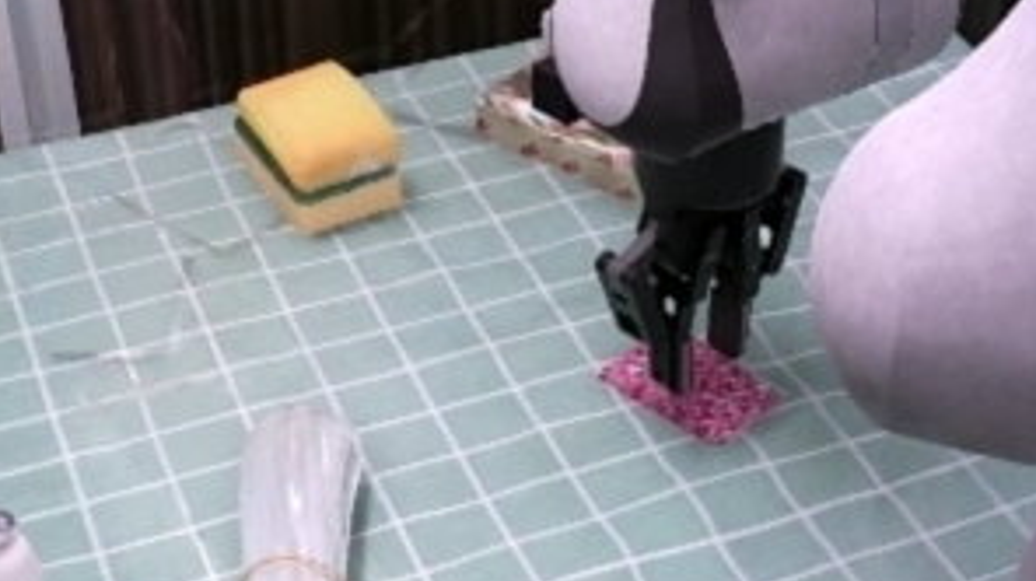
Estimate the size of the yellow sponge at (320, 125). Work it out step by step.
Real size ≈ 7.3 cm
Endpoints: (262, 145), (377, 107)
Apparent size = √((377 - 262)² + (145 - 107)²) = 121 px
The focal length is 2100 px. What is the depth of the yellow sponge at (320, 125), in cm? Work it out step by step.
Depth = focal length · real size / apparent size = 2100 · 7.3 / 121 = 126.7 cm
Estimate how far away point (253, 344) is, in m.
1.168
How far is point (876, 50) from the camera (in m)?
0.863
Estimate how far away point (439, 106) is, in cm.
136.4
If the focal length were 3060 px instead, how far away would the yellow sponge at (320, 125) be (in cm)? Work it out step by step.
Depth = focal length · real size / apparent size = 3060 · 7.3 / 121 = 184.6 cm
